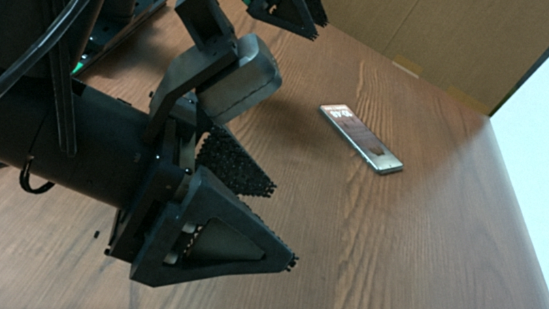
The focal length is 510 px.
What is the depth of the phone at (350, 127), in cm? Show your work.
Actual size ≈ 16.5 cm
Edge pixels: (328, 104), (391, 171)
Apparent size = √((391 − 328)² + (171 − 104)²) = 92 px
Depth = focal length × actual size ÷ apparent size = 510 × 16.5 ÷ 92 = 91.5 cm
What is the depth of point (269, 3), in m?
0.612
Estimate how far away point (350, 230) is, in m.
0.674
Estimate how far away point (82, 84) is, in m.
0.275
